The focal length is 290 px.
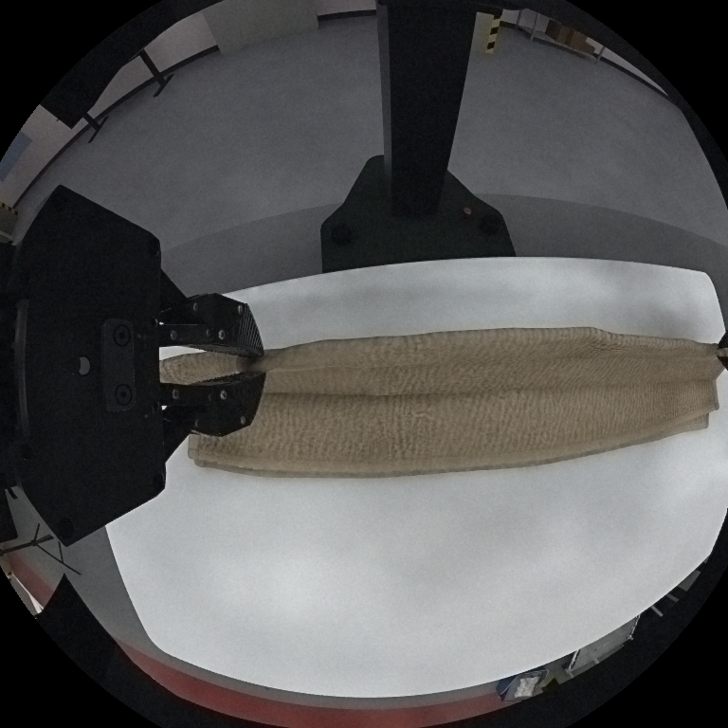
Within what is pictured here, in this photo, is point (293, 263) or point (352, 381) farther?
point (293, 263)

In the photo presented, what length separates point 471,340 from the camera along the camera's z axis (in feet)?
0.633

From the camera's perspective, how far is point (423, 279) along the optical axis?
292 millimetres

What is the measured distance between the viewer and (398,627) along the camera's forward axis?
0.236 m

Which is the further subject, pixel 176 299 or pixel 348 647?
pixel 348 647

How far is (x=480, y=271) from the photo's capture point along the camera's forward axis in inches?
11.34

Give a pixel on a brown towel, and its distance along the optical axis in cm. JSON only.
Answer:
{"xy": [605, 392], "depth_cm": 24.6}

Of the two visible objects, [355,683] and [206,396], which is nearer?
[206,396]

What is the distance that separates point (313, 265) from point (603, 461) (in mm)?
1162

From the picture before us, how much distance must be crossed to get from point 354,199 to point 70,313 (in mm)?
957

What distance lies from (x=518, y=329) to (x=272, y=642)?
0.466m

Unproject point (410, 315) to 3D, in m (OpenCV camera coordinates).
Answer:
(0.048, -0.050, 0.287)

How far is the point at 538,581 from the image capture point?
0.752ft

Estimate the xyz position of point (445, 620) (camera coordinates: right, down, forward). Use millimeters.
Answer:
(96, 302, 233)

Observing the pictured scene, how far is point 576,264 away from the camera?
28.0 centimetres

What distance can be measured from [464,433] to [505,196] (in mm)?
1400

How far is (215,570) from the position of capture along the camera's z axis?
0.262 m

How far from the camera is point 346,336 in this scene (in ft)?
0.949
